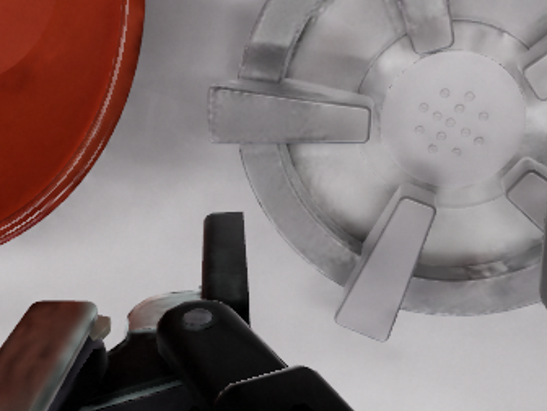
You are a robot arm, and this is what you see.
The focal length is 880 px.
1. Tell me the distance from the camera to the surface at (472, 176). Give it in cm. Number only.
26.9
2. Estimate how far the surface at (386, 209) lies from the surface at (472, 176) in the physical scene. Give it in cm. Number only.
2.8
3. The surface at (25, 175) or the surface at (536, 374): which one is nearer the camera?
surface at (25, 175)
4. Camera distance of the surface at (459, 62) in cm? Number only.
25.8
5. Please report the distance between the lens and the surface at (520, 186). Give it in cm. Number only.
25.6
